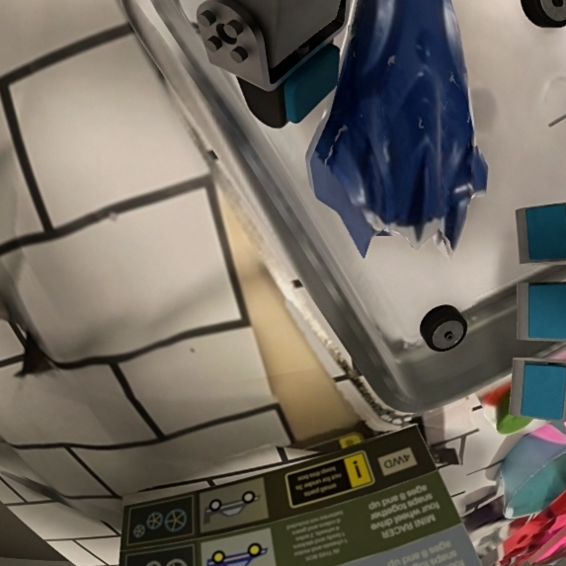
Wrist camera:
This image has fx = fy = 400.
Now find how far the spot at <261, 525> is from the blue car body shell located at <421, 116>. Don't use digits. Answer: Two hundred thirty-nine millimetres.
Distance of the black wheel located at <546, 2> relative to the spot at <404, 60>? Don't use digits. Answer: Seventy-six millimetres.
Given 120 millimetres, is the spot at <285, 523> nearer the camera than that? Return a boolean. Answer: False
